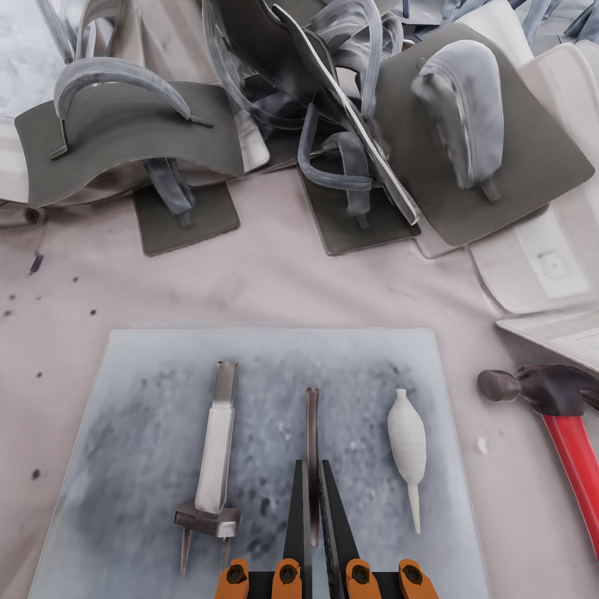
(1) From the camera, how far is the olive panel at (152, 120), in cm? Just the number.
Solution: 22.6
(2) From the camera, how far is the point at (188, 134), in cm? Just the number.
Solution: 23.5
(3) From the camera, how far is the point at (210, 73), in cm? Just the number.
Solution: 27.8
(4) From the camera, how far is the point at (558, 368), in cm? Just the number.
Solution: 18.7
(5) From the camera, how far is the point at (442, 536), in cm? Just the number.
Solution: 14.9
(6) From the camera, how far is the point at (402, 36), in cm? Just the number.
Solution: 28.7
